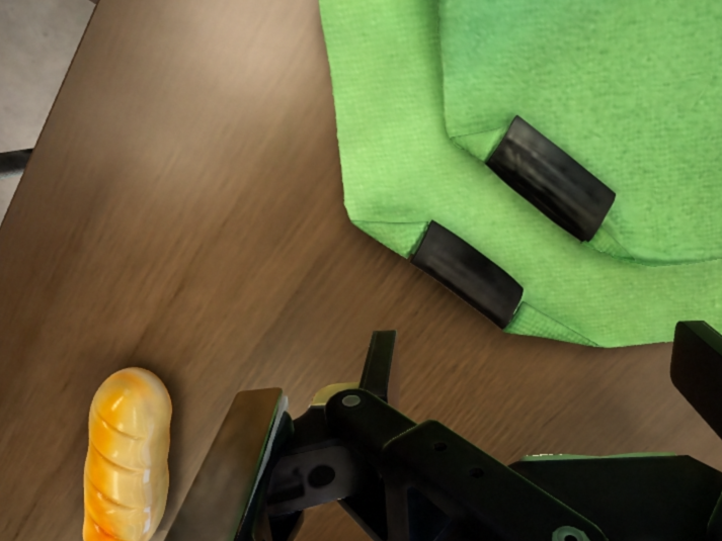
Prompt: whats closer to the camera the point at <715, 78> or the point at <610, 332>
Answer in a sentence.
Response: That would be the point at <715, 78>.

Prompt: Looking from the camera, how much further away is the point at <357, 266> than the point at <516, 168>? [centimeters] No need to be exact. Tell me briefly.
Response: 3 cm.

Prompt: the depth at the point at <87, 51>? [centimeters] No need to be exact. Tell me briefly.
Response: 19 cm, roughly.

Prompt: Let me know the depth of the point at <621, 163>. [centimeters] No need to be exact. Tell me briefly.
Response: 17 cm, roughly.

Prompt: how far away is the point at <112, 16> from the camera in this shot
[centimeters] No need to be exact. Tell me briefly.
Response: 18 cm or so.

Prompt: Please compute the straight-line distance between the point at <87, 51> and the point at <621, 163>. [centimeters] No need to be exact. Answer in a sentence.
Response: It comes to 19 cm.

